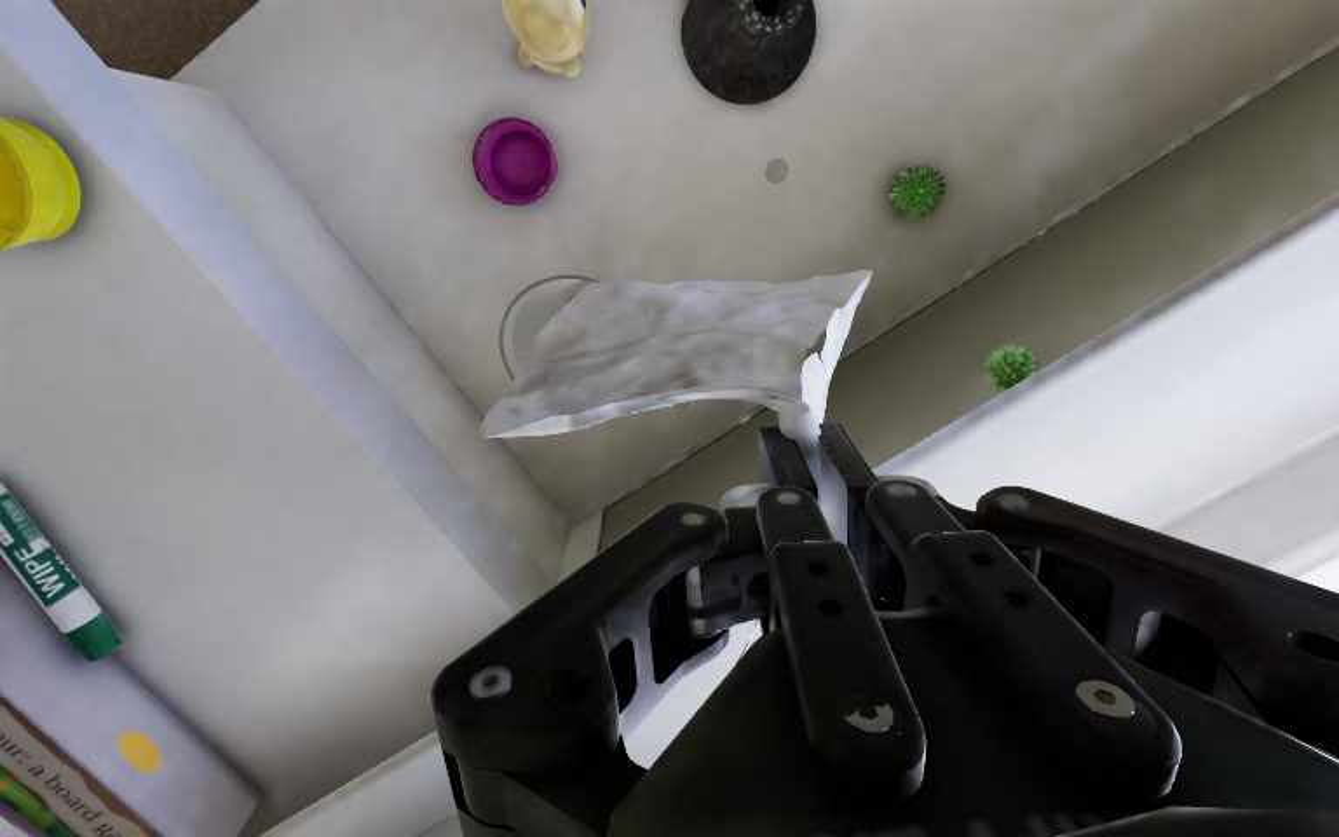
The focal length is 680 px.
**For the purple cup at (527, 159), is its width over 8 centimeters?**
No.

**What's the distance to the purple cup at (527, 159) from the camera position?**
50.7 centimeters.

**Give me the range from the camera to the white paper towel at (717, 346).**
21.5 centimeters.

**The green spiky ball at (923, 201) — depth?**
49.4 centimeters.

